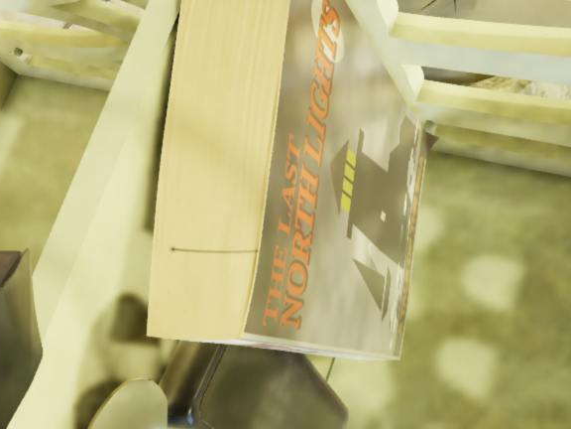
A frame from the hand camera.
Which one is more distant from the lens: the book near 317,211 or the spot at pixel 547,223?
The spot at pixel 547,223 is further.
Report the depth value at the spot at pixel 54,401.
Around 7.5 inches.
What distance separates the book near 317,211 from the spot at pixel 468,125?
Around 6.7 inches, point to point.
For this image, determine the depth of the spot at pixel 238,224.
6.8 inches or so.
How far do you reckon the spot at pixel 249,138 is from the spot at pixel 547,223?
About 9.4 inches, straight-line.
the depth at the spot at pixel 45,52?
About 18.5 inches from the camera.
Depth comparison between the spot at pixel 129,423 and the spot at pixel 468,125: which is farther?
The spot at pixel 468,125 lies farther out.
